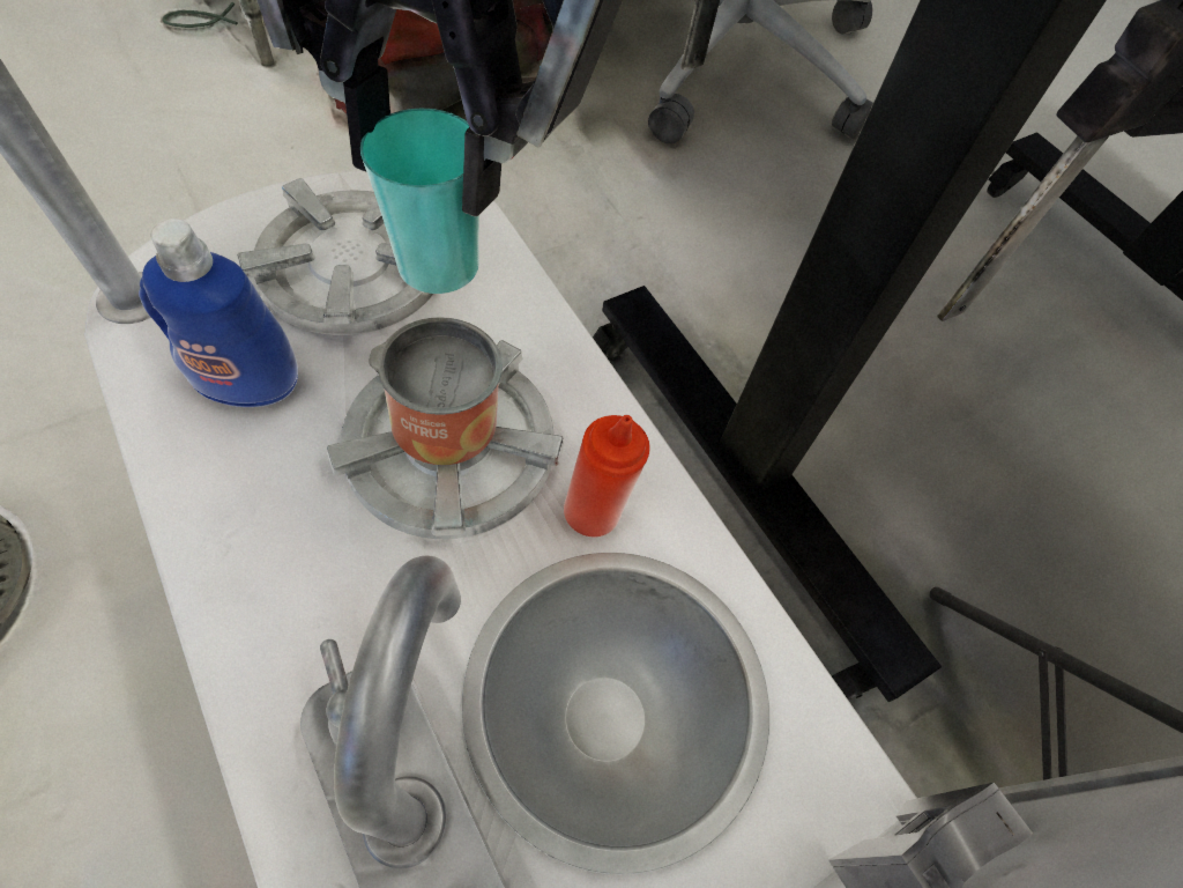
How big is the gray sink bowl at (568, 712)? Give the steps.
Actual size ≈ 16.3 cm
Opposite edges: (615, 552), (615, 873)
Size in pixels = 873 - 552 = 321 px
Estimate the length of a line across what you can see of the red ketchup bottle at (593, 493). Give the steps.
Actual size ≈ 3.4 cm
Opposite edges: (569, 484), (624, 506)
Size in pixels = √((624 - 569)² + (506 - 484)²) = 59 px
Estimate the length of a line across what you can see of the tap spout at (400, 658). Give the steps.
Actual size ≈ 9.4 cm
Opposite edges: (372, 835), (417, 557)
Size in pixels = √((417 - 372)² + (835 - 557)²) = 282 px
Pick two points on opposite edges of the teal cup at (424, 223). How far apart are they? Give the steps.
Actual size ≈ 7.9 cm
Opposite edges: (411, 108), (432, 293)
Size in pixels = √((432 - 411)² + (293 - 108)²) = 186 px
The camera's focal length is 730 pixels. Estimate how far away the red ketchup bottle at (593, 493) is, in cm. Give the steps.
Distance from the camera = focal length · actual size / size in pixels = 730 · 3.4 / 59 = 42.1 cm
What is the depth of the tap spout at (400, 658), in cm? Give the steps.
Distance from the camera = focal length · actual size / size in pixels = 730 · 9.4 / 282 = 24.3 cm
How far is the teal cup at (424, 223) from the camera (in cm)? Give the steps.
Distance from the camera = focal length · actual size / size in pixels = 730 · 7.9 / 186 = 31.0 cm
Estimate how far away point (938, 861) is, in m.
0.247
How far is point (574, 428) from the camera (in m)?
0.481
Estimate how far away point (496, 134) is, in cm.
27.6
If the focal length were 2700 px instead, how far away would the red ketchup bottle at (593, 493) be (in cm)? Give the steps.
Distance from the camera = focal length · actual size / size in pixels = 2700 · 3.4 / 59 = 155.6 cm
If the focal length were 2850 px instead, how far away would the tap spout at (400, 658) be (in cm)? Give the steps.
Distance from the camera = focal length · actual size / size in pixels = 2850 · 9.4 / 282 = 95.0 cm
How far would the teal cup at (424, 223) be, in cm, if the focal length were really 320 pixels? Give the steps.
Distance from the camera = focal length · actual size / size in pixels = 320 · 7.9 / 186 = 13.6 cm
